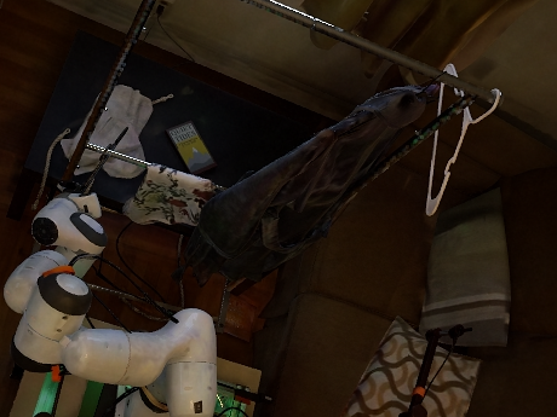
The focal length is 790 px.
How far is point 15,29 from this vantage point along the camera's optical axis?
308.4 cm

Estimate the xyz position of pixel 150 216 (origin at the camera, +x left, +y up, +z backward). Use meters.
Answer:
(0.386, -0.026, -2.375)

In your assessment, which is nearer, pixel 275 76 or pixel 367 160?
pixel 367 160

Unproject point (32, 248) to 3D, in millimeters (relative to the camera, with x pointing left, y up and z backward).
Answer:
(850, -138, -2707)

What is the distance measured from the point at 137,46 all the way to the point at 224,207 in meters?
1.569

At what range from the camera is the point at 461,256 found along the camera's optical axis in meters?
2.845

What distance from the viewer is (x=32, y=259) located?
167.0 cm

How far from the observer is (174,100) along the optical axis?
273.6cm

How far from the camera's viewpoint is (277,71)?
334.9 centimetres

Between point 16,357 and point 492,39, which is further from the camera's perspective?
point 492,39

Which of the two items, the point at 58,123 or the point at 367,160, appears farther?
the point at 58,123

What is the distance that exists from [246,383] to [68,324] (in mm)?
766

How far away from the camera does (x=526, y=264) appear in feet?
9.146

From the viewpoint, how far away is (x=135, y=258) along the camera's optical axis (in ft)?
9.690

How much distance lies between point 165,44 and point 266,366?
141.1 centimetres

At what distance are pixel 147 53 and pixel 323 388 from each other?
1591mm

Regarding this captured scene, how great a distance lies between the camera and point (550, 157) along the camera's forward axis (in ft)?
9.934

